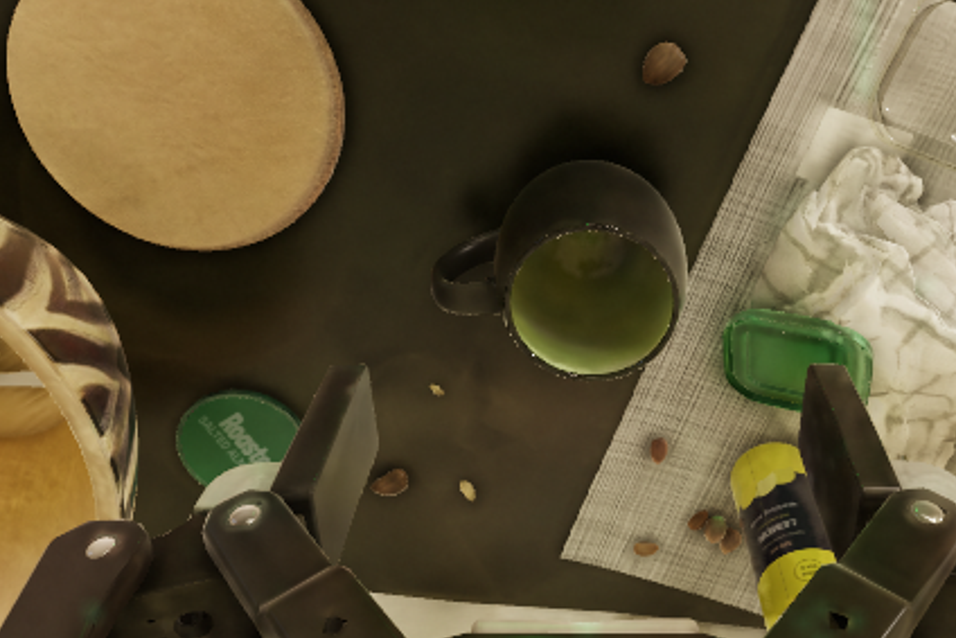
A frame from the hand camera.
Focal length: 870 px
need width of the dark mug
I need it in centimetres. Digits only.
10.6
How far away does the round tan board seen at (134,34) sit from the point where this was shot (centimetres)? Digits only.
47.4
